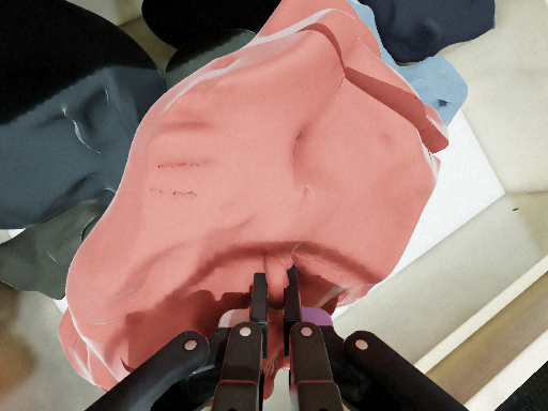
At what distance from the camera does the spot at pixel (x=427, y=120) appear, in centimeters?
15.4 cm
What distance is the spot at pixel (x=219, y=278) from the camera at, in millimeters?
148 mm
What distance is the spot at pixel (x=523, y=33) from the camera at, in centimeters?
31.0 cm
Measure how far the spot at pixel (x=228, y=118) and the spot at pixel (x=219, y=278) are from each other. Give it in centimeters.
8.0 cm
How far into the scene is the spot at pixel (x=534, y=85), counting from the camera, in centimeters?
32.6 cm
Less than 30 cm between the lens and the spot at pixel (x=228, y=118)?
yep
